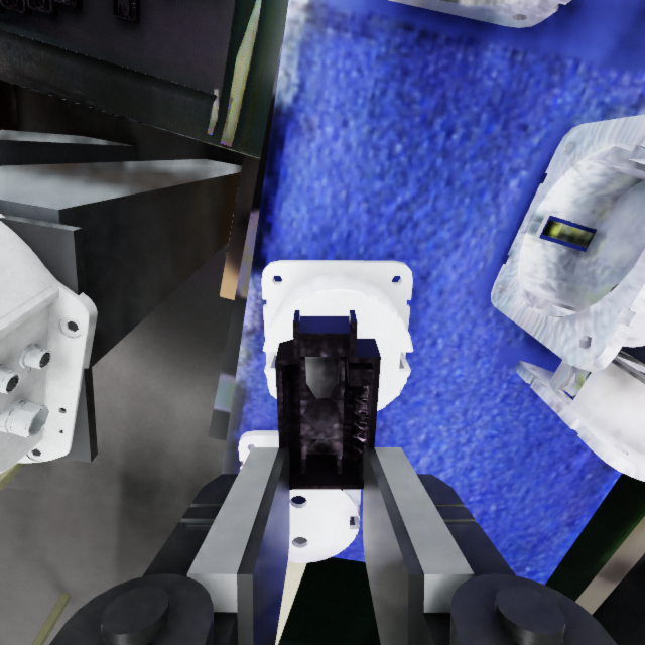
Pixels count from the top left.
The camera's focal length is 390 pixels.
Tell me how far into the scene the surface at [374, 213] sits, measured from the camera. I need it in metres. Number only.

0.109

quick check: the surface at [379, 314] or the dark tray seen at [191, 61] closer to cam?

surface at [379, 314]

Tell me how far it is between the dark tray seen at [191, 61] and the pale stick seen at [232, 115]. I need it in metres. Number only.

0.047

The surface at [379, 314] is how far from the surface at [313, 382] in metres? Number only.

0.038

